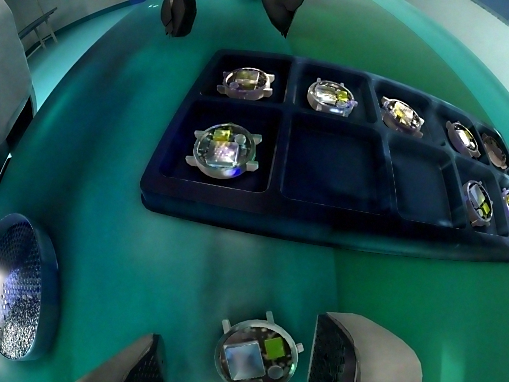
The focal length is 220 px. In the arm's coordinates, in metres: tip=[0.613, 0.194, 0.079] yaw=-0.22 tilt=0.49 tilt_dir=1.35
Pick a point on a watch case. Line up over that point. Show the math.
Watch case: pixel (460, 138)
Spot straight below the gripper: (238, 343)
Gap right in the image ≈ 0.194 m
Gap up in the image ≈ 0.130 m
Image right, in the arm's axes = (cos(yaw), sin(yaw)) = (cos(-0.22), sin(-0.22)) = (0.976, -0.218)
Image up, in the arm's axes = (-sin(yaw), cos(yaw)) = (0.218, 0.976)
Move = gap right · image right + gap up · image up = 0.194 · (0.976, -0.218) + 0.130 · (0.218, 0.976) = (0.218, 0.085) m
New position = tip + move = (0.613, 0.194) + (0.218, 0.085) = (0.831, 0.279) m
Length of the move = √(0.218² + 0.085²) = 0.234 m
Lined up already (within 0.02 m)? 0.234 ≥ 0.02, so no
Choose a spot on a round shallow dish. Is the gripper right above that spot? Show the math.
Round shallow dish: pixel (38, 272)
Spot straight below the gripper: (238, 343)
Gap right in the image ≈ -0.135 m
Gap up in the image ≈ 0.016 m
Image right, in the arm's axes = (cos(yaw), sin(yaw)) = (cos(-0.22), sin(-0.22)) = (0.976, -0.218)
Image up, in the arm's axes = (-sin(yaw), cos(yaw)) = (0.218, 0.976)
Move = gap right · image right + gap up · image up = -0.135 · (0.976, -0.218) + 0.016 · (0.218, 0.976) = (-0.128, 0.045) m
New position = tip + move = (0.613, 0.194) + (-0.128, 0.045) = (0.485, 0.239) m
Length of the move = √((-0.128)² + 0.045²) = 0.136 m
Lined up (within 0.02 m)? 0.136 ≥ 0.02, so no
